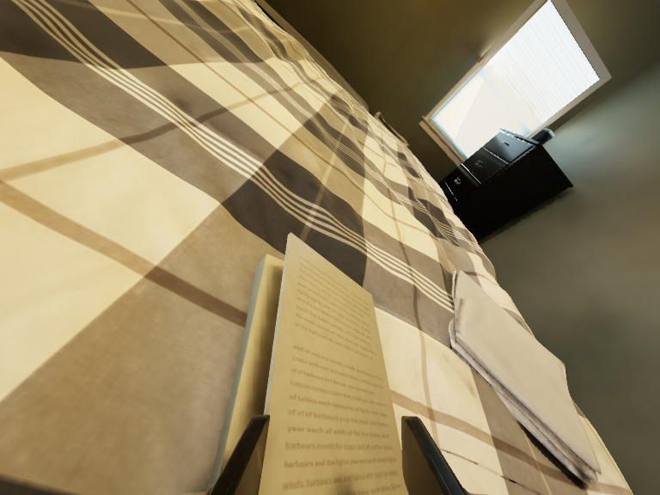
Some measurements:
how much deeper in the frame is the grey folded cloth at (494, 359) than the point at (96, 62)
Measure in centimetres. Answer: 6.6 centimetres
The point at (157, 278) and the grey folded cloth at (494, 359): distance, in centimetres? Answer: 35.0 centimetres
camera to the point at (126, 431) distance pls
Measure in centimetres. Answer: 8.4 centimetres
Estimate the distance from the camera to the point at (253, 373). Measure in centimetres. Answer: 11.2 centimetres
